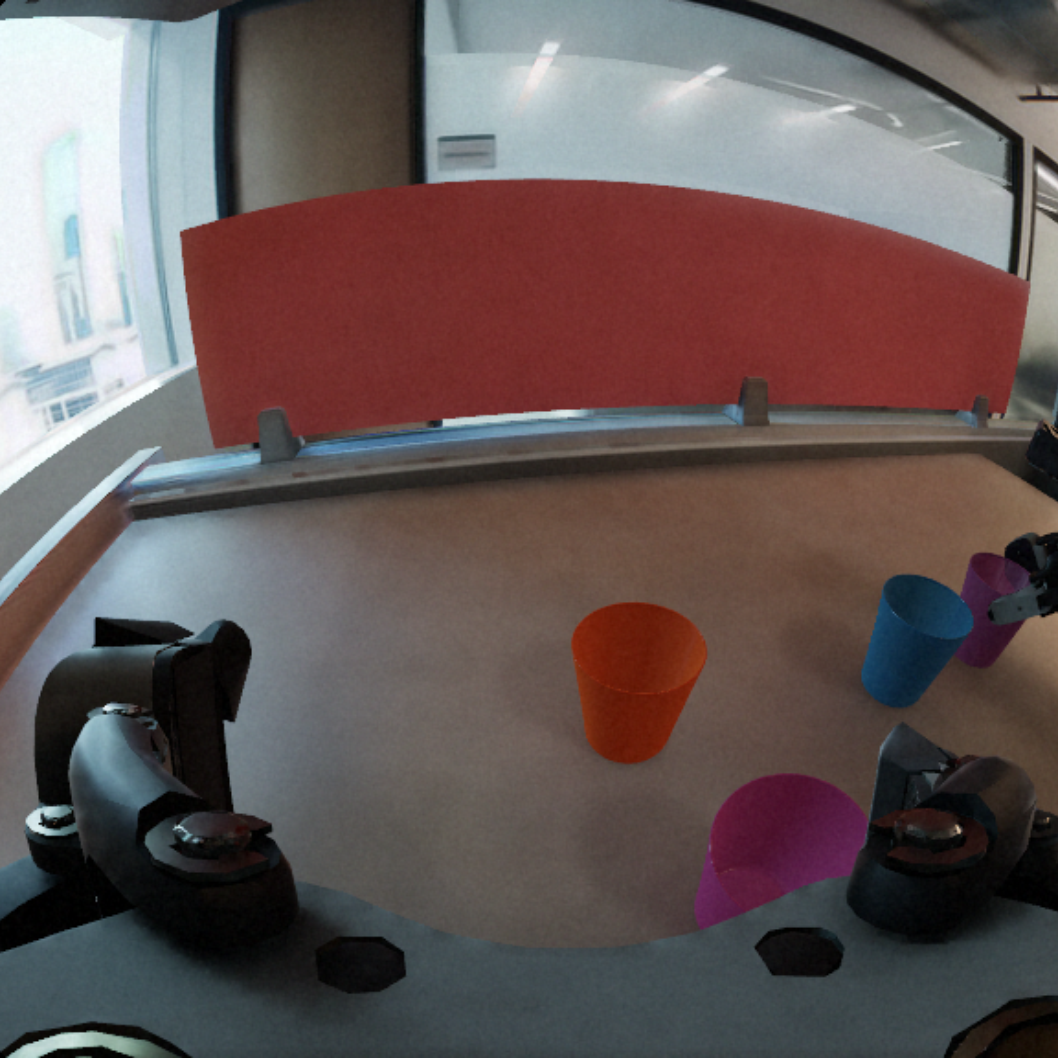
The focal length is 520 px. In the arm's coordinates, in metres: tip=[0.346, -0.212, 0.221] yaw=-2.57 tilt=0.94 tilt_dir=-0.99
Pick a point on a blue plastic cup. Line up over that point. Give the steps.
Blue plastic cup: at (937, 616)
Where the gripper would land: (557, 962)
Error right in the picture ≈ 0.307 m
Error up in the picture ≈ 0.188 m
Picture right, in the arm's axes = (cos(yaw), sin(yaw)) = (cos(-2.57), sin(-2.57)) = (-0.841, -0.541)
Picture up, in the arm's axes = (-sin(yaw), cos(yaw)) = (0.541, -0.841)
Move = error right · picture right + error up · picture up = 0.307 · (-0.841, -0.541) + 0.188 · (0.541, -0.841) = (-0.156, -0.324) m
New position = tip + move = (0.346, -0.212) + (-0.156, -0.324) = (0.190, -0.536) m
Distance to move = √((-0.156)² + (-0.324)²) = 0.360 m
Lined up to begin with (within 0.02 m)? 0.360 ≥ 0.02, so no
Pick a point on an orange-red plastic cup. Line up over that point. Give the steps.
Orange-red plastic cup: at (638, 658)
Where the gripper would land: (557, 962)
Error right in the picture ≈ 0.057 m
Error up in the picture ≈ 0.189 m
Picture right, in the arm's axes = (cos(yaw), sin(yaw)) = (cos(-2.57), sin(-2.57)) = (-0.841, -0.541)
Picture up, in the arm's axes = (-sin(yaw), cos(yaw)) = (0.541, -0.841)
Move = error right · picture right + error up · picture up = 0.057 · (-0.841, -0.541) + 0.189 · (0.541, -0.841) = (0.054, -0.190) m
New position = tip + move = (0.346, -0.212) + (0.054, -0.190) = (0.400, -0.402) m
Distance to move = √(0.054² + (-0.190)²) = 0.198 m
Lined up to begin with (within 0.02 m)? 0.198 ≥ 0.02, so no
